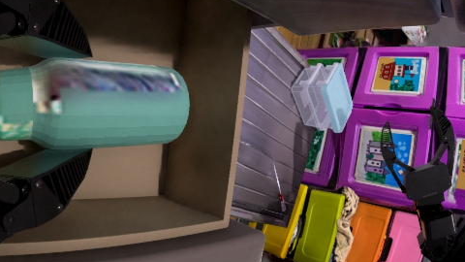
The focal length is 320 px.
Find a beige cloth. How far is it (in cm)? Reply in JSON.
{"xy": [345, 234], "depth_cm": 107.7}
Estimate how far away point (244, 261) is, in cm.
20.3
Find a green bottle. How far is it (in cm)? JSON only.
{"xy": [115, 106], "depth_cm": 16.4}
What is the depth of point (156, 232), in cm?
17.5
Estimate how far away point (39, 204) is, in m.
0.121
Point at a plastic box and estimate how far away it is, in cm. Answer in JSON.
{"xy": [323, 118], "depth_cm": 59.5}
